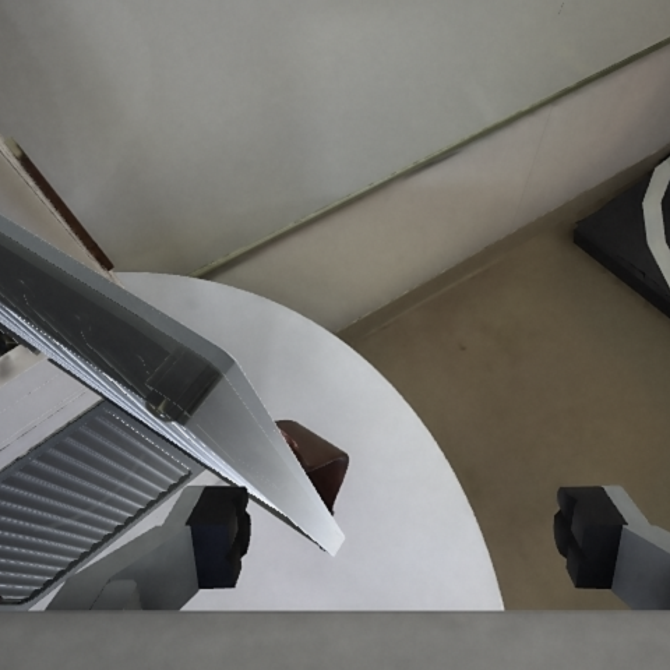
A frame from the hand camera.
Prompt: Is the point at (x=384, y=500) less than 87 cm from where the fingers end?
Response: yes

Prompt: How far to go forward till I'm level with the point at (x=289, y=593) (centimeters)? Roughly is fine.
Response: Close to 29 cm.

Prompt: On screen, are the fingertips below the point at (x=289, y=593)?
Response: No.

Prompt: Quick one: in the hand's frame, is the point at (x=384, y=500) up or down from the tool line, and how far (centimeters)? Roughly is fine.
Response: Move 26 cm down.

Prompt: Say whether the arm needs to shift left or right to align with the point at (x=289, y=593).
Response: The answer is left.

